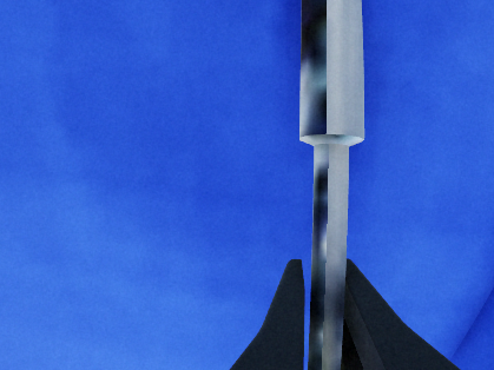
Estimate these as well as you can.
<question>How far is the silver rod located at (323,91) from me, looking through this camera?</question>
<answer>8.3 centimetres</answer>
